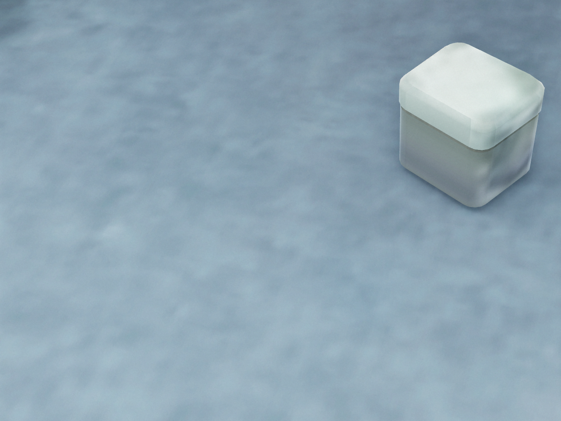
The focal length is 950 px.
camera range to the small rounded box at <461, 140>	244 mm
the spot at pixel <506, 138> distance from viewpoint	246 mm
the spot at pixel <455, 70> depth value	251 mm
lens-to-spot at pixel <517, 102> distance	241 mm
